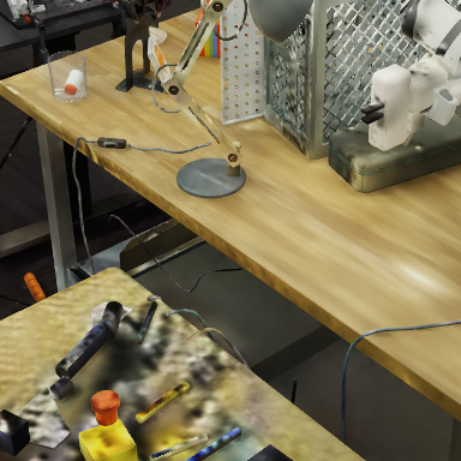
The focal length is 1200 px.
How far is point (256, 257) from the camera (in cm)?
237.4
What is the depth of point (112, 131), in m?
2.758
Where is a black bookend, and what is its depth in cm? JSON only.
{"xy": [132, 81], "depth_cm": 291.6}
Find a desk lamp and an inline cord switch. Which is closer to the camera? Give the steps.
Desk lamp: pixel (287, 16), depth ≈ 229.0 cm
Inline cord switch: pixel (117, 143), depth ≈ 268.5 cm
Depths: 229.0 < 268.5
Answer: desk lamp
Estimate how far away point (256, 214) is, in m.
2.495
